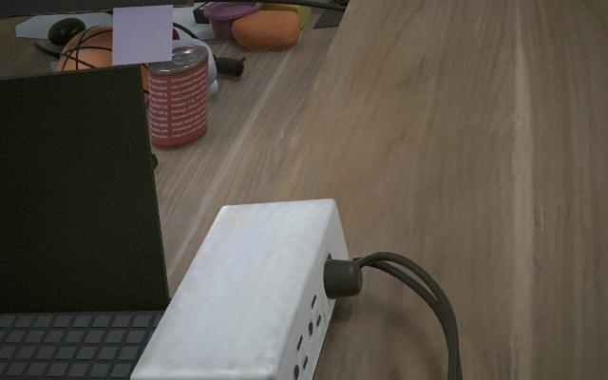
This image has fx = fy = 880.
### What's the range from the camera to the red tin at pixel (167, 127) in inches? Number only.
38.4

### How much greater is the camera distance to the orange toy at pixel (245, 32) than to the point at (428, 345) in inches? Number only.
29.5

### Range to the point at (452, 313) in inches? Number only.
16.5

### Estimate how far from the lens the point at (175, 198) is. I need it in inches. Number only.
35.4

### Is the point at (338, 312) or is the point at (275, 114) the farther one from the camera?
point at (275, 114)

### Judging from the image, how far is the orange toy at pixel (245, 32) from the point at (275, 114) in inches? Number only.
8.5

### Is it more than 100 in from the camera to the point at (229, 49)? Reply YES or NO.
NO

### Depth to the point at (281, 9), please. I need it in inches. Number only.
49.1

